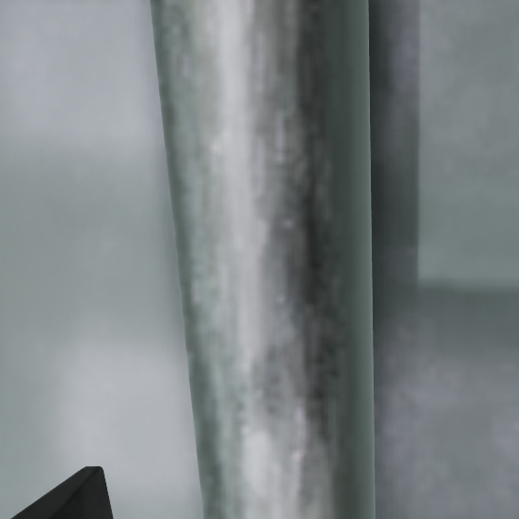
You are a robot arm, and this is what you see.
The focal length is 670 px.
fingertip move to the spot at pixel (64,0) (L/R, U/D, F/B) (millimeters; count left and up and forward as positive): (54, 72, 73)
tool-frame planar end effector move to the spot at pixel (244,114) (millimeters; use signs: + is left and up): (12, 57)
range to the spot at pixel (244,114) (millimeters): 110
